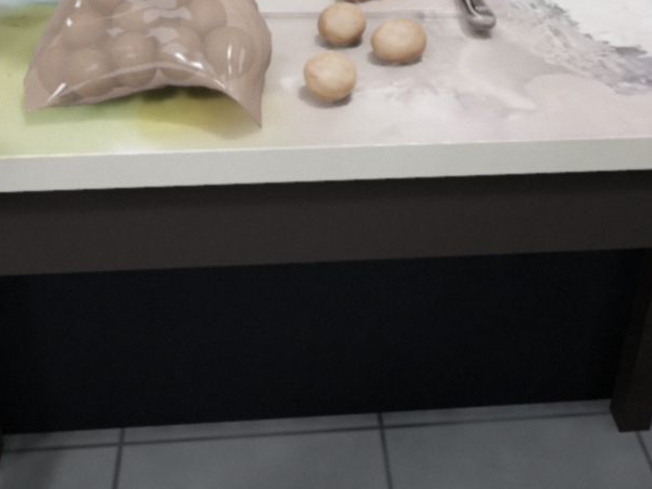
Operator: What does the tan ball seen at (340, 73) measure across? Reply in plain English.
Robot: Around 3.4cm across.
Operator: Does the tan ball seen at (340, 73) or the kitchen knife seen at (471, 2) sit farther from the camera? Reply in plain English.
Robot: The kitchen knife is the farther one.
